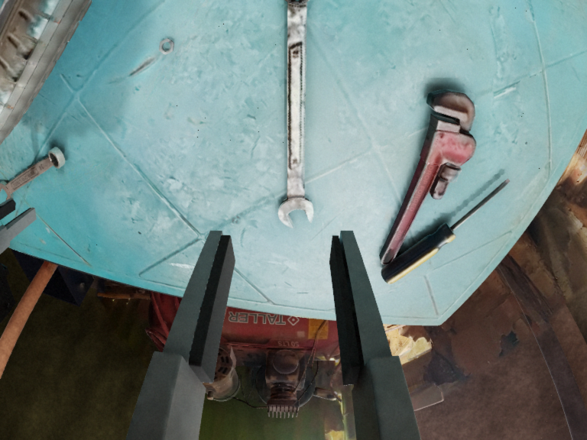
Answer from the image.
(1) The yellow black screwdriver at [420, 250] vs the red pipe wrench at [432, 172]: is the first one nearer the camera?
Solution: no
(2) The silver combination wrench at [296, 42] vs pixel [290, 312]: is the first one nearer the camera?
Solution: yes
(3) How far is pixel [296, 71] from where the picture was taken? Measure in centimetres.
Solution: 17.8 cm
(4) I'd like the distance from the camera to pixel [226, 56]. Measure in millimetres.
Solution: 177 mm
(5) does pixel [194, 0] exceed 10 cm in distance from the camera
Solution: yes
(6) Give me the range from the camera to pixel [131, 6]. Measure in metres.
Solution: 0.145 m
